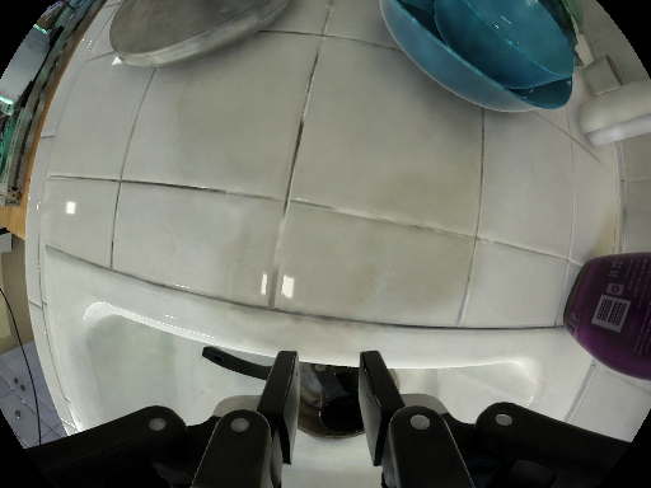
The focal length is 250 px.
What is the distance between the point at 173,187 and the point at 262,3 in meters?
0.12

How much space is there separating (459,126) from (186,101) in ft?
0.55

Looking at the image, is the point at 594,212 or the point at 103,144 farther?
the point at 594,212

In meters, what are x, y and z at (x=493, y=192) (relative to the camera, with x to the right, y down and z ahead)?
(0.105, -0.032, 0.130)

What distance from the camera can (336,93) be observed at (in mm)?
122

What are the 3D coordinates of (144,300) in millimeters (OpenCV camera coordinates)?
(-109, 34, 121)

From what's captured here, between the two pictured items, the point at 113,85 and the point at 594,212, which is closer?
the point at 113,85

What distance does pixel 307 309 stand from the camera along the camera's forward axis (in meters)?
0.13

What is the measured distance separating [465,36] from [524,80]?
0.04 m

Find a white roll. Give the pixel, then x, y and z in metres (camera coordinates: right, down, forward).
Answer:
[582, 125], at (0.243, -0.112, 0.127)

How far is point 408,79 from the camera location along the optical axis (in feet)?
0.41

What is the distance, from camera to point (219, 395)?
1.090 ft

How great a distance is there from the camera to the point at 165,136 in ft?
0.39

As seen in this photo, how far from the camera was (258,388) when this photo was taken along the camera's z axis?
336mm

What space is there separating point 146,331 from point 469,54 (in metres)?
0.38

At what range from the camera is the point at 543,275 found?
5.33 inches

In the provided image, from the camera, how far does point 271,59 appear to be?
0.392 ft
